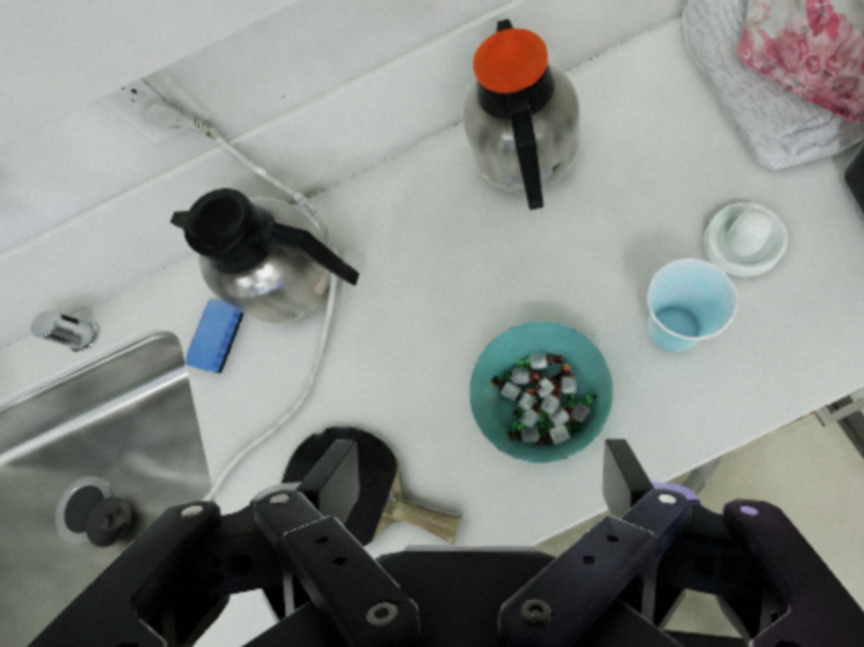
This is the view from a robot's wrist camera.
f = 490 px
Operator: If you want to line up with the surface at <159, 31>, is it a left or a right move?
Robot: Left.
Operator: Tell me the sideways distance I'd have to cover to line up with the surface at <39, 68>.
Robot: 21.2 centimeters left.
Operator: What is the depth value of the surface at <39, 68>?
Robot: About 23.5 centimeters.
